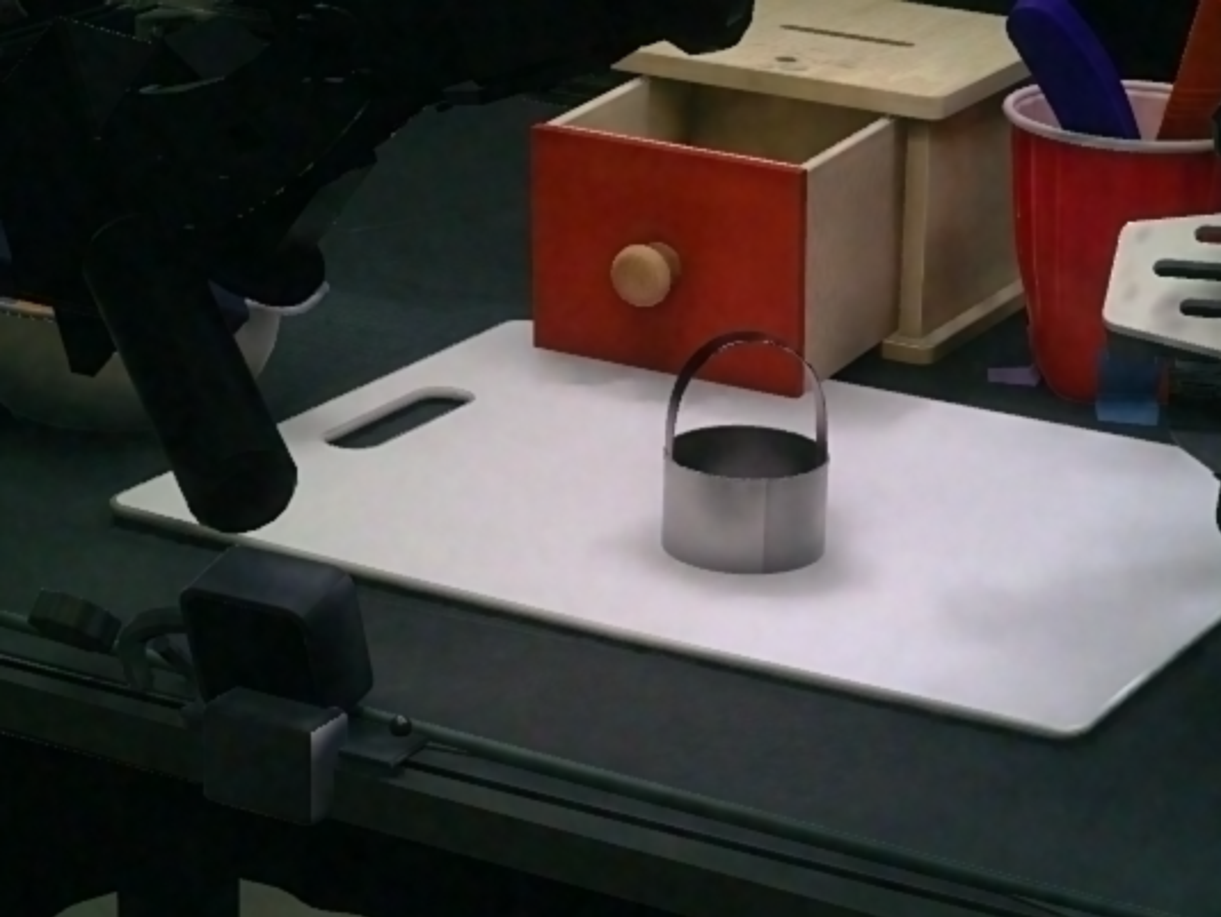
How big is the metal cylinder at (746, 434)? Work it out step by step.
Actual size ~ 7.9 cm
Edge pixels: (743, 573), (750, 331)
Size in pixels = sqrt((750 - 743)**2 + (573 - 331)**2) = 242 px
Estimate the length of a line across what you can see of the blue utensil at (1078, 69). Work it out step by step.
Actual size ~ 2.7 cm
Edge pixels: (1042, 91), (1106, 54)
Size in pixels = sqrt((1106 - 1042)**2 + (91 - 54)**2) = 74 px
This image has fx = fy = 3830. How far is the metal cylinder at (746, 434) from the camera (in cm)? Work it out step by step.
Depth = focal length * actual size / size in pixels = 3830 * 7.9 / 242 = 125.0 cm
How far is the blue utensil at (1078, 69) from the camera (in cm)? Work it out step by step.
Depth = focal length * actual size / size in pixels = 3830 * 2.7 / 74 = 139.7 cm
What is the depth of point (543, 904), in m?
2.094
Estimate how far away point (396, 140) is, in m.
1.809
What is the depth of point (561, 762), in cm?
111.3
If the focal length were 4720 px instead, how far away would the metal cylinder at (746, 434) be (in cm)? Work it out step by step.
Depth = focal length * actual size / size in pixels = 4720 * 7.9 / 242 = 154.1 cm
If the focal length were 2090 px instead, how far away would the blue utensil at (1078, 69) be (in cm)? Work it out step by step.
Depth = focal length * actual size / size in pixels = 2090 * 2.7 / 74 = 76.3 cm
